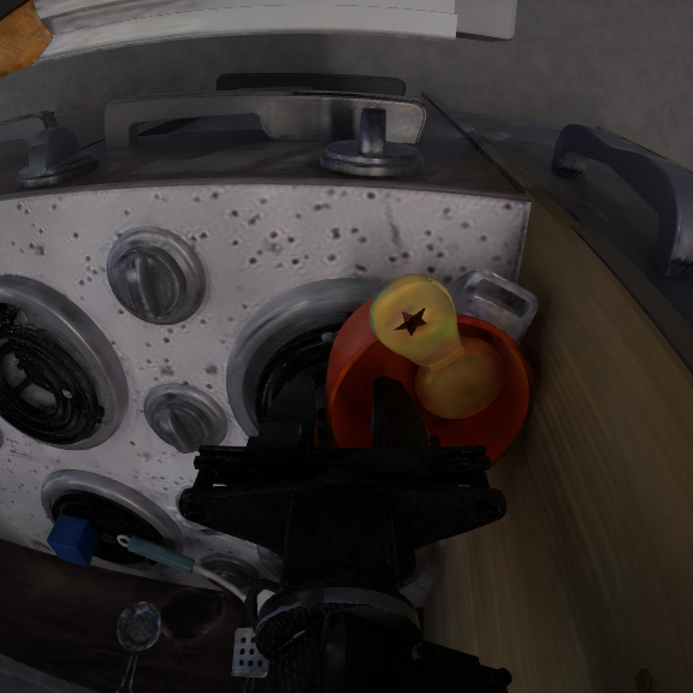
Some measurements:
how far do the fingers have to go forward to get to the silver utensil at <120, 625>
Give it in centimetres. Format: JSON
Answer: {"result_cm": 3.2}
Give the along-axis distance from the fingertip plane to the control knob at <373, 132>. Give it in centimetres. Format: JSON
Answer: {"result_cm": 7.5}
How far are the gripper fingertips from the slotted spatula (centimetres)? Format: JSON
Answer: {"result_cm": 26.5}
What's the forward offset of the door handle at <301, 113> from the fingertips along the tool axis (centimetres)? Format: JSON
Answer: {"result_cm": 16.7}
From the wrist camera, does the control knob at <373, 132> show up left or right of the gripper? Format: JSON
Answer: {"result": "right"}
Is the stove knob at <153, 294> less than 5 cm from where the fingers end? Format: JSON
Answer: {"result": false}
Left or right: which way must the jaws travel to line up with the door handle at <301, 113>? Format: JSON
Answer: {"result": "left"}
